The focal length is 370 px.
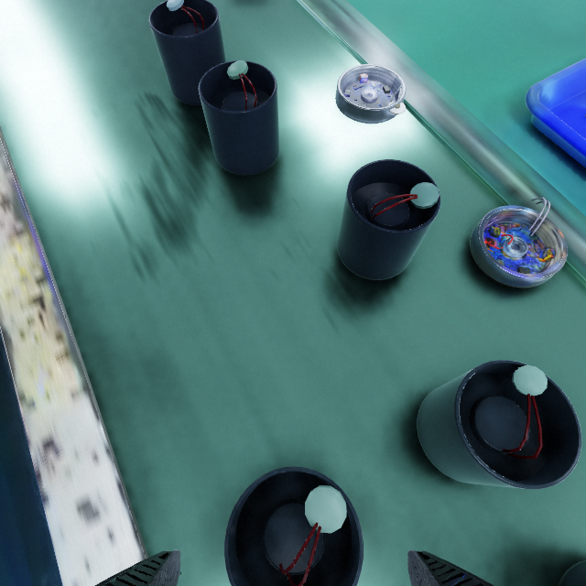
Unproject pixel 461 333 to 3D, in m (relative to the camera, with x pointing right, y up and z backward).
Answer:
(0.128, -0.031, -0.283)

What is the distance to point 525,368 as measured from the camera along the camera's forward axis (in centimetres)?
19.7

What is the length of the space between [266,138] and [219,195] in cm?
6.5

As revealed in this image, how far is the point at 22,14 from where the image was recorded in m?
0.455

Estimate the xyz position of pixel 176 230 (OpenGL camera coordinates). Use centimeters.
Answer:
(-10.1, 5.4, -32.2)

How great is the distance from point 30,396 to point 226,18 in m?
0.460

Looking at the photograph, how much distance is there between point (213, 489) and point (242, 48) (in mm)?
449

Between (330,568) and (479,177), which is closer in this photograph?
(330,568)

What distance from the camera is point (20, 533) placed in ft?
0.737

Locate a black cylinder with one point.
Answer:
(499, 433)

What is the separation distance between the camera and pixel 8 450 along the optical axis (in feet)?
0.801

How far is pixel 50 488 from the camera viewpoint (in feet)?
0.766

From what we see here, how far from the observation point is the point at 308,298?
0.295 m

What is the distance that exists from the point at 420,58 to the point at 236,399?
41.1 centimetres

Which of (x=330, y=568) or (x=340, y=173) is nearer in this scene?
(x=330, y=568)

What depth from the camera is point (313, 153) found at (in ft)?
1.180

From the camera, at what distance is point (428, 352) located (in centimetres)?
27.6

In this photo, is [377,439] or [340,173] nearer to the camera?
[377,439]
